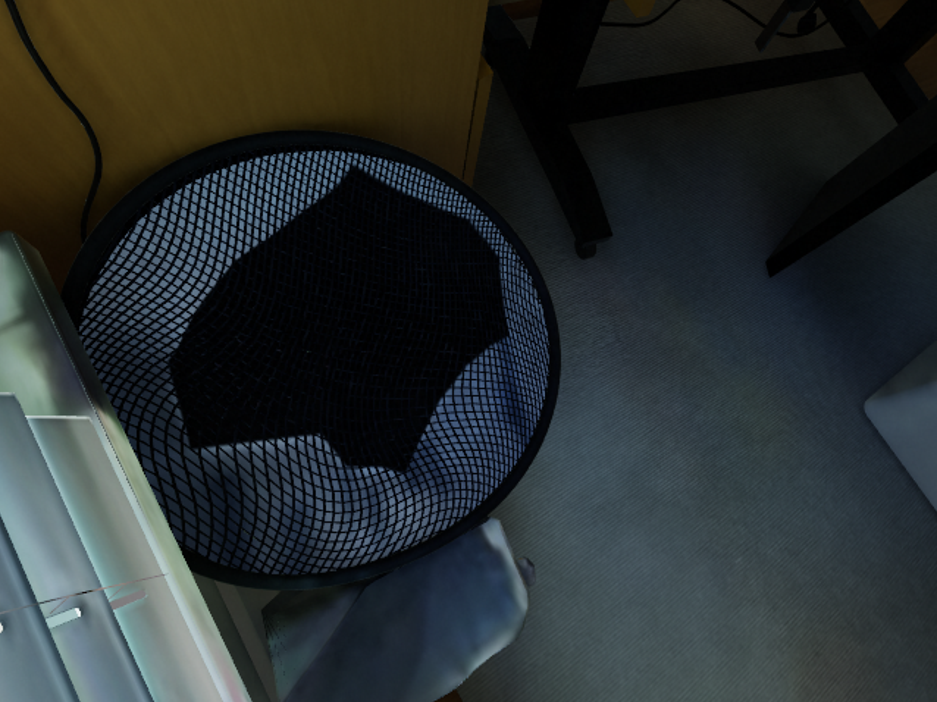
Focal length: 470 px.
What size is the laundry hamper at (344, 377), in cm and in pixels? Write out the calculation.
Real size ≈ 39.5 cm
Endpoints: (231, 138), (428, 554)
Size in pixels = √((428 − 231)² + (554 − 138)²) = 460 px
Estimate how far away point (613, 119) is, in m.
1.179
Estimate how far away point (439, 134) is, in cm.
51.7
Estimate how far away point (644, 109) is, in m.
1.068
